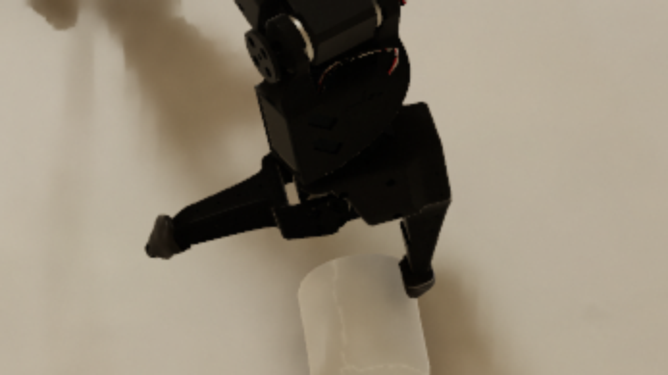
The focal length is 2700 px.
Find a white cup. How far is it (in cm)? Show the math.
Pixel: (384, 364)
Endpoints: (306, 344), (421, 322)
Size in the image = √((421 − 306)² + (344 − 322)²) = 117 px
Real size ≈ 5.4 cm
Depth = focal length × real size ÷ size in the image = 2700 × 5.4 ÷ 117 = 124.6 cm
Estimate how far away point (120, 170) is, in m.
1.339
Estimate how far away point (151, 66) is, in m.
1.369
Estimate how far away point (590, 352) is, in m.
1.302
